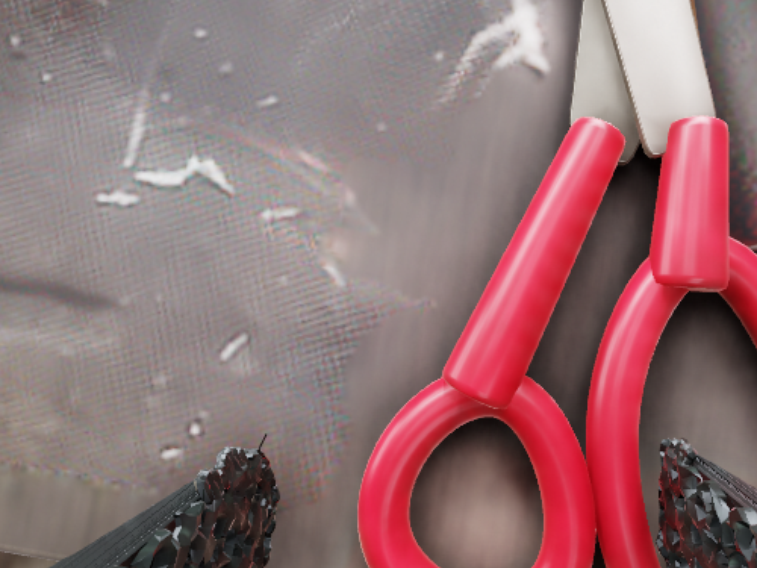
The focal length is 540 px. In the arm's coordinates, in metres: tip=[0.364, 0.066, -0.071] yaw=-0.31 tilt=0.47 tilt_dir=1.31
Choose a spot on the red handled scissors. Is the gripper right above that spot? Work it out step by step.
Red handled scissors: at (654, 61)
Going straight down, the gripper lands at: (463, 460)
Offset right in the image: about 0.036 m
Offset up in the image: about 0.075 m
Image right, in the arm's axes = (cos(yaw), sin(yaw)) = (cos(-0.31), sin(-0.31)) = (0.952, -0.305)
Image up, in the arm's axes = (-sin(yaw), cos(yaw)) = (0.305, 0.952)
Move = offset right * image right + offset up * image up = 0.036 * (0.952, -0.305) + 0.075 * (0.305, 0.952) = (0.057, 0.060) m
Goal = tip + move = (0.364, 0.066) + (0.057, 0.060) = (0.421, 0.126) m
Length of the move = sqrt(0.057^2 + 0.060^2) = 0.083 m
Lined up (within 0.02 m)? 0.083 >= 0.02, so no
